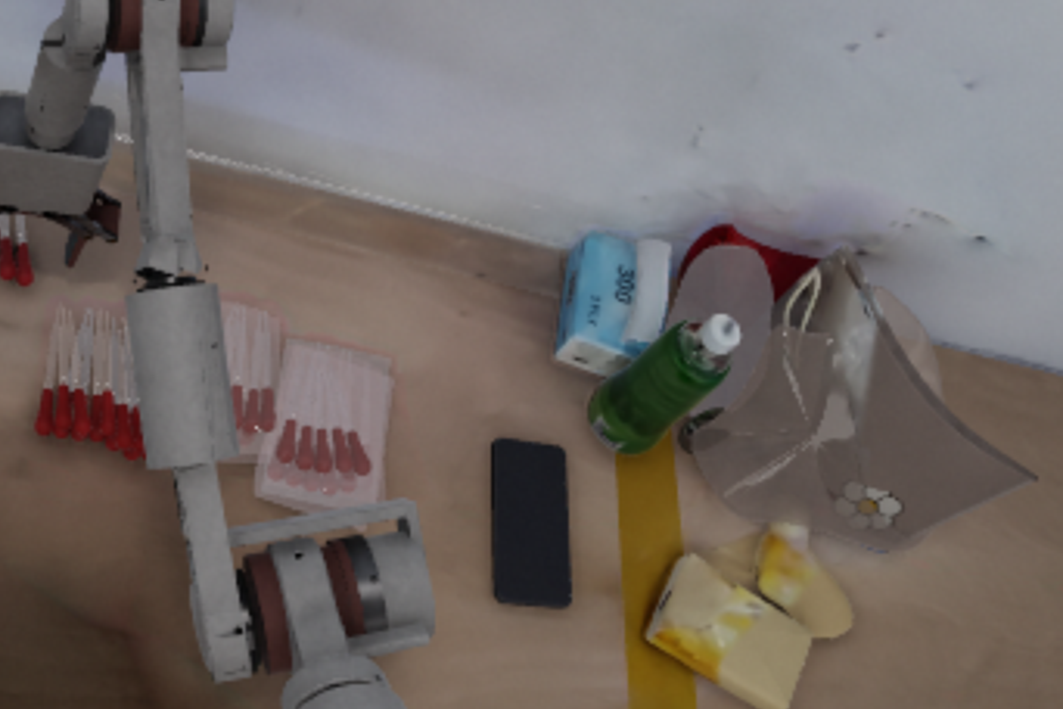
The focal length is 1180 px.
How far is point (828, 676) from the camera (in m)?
1.083
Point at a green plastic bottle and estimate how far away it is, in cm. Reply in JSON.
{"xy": [679, 362], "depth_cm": 96.0}
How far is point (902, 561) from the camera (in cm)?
119.0
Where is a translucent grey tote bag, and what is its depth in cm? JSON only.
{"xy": [940, 480], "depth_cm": 104.4}
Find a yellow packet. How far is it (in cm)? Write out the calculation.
Position in the image: (741, 639)
Edges: (662, 591), (798, 679)
Size in pixels = √((798 - 662)² + (679 - 591)²) = 162 px
Actual size ≈ 14.8 cm
Distance = focal length · actual size / size in pixels = 1180 · 14.8 / 162 = 107.8 cm
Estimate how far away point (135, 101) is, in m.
0.606
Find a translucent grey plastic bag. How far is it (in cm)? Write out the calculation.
Position in the image: (766, 464)
Edges: (721, 501), (854, 433)
Size in pixels = √((854 - 721)² + (501 - 433)²) = 149 px
Actual size ≈ 13.8 cm
Distance = focal length · actual size / size in pixels = 1180 · 13.8 / 149 = 109.3 cm
